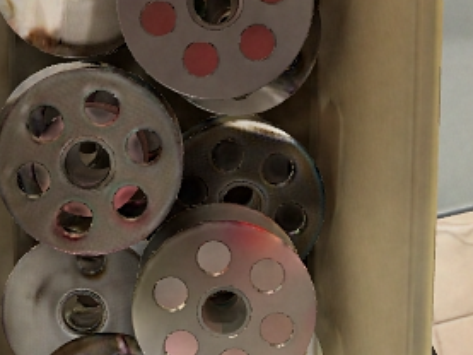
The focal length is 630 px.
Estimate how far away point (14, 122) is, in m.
0.09
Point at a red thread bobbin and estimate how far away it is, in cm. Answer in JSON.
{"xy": [214, 70], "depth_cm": 8.6}
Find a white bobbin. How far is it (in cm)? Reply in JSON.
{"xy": [43, 17], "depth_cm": 9.6}
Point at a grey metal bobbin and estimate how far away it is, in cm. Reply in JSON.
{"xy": [50, 147], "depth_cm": 8.7}
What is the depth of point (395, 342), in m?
0.08
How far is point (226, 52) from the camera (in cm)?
8.5
